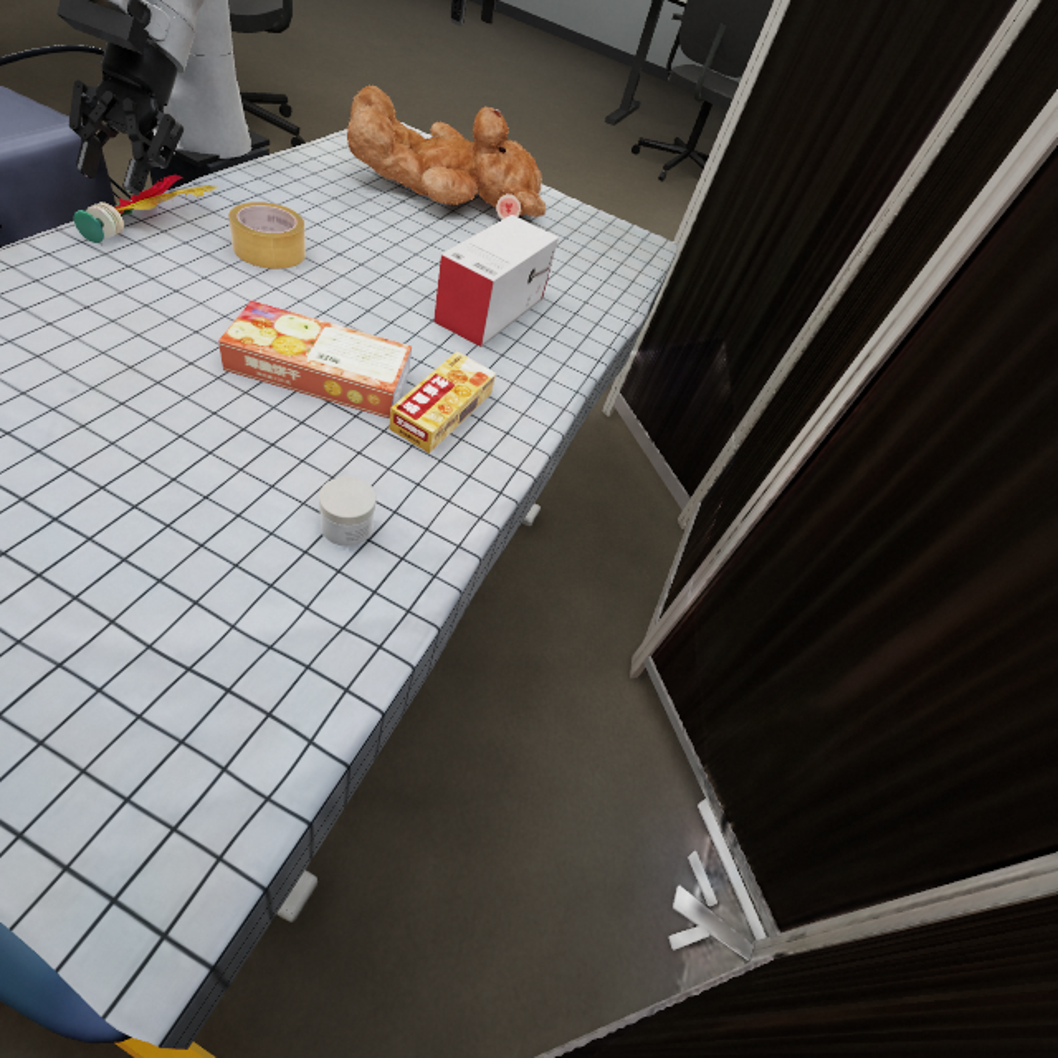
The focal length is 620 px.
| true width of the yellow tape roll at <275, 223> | 9.7 cm |
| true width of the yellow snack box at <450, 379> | 6.7 cm |
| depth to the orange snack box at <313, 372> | 70.7 cm |
